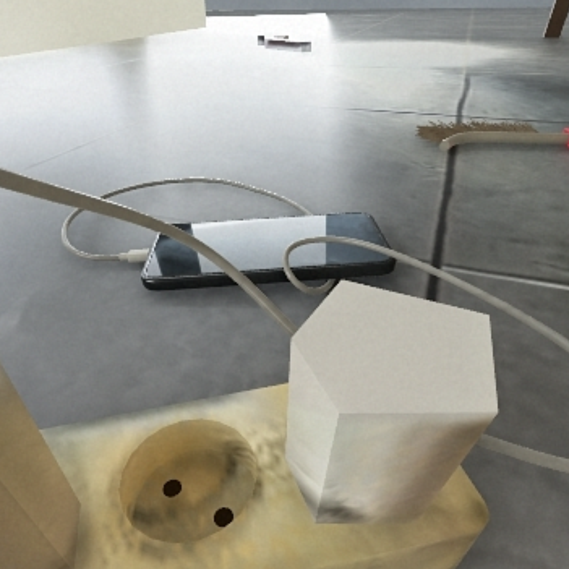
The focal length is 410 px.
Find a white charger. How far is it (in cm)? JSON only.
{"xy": [376, 372], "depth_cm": 7.0}
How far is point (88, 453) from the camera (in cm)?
11.6
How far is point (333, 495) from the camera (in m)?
0.087
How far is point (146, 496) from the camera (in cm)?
12.3
